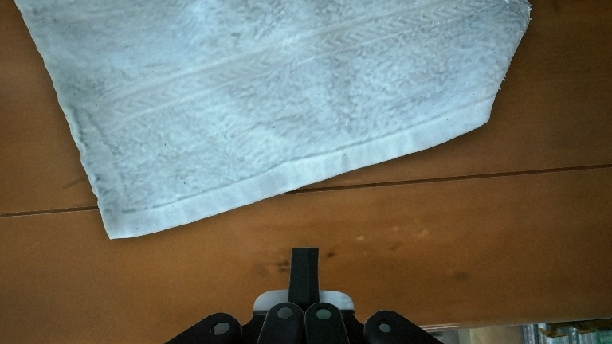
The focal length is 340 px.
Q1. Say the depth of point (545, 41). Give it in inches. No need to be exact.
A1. Its depth is about 7 in.

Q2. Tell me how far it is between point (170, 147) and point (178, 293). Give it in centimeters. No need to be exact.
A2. About 8 cm apart.

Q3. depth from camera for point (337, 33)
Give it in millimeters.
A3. About 175 mm.

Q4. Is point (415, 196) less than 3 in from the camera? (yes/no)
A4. No

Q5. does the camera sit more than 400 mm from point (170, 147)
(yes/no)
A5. No

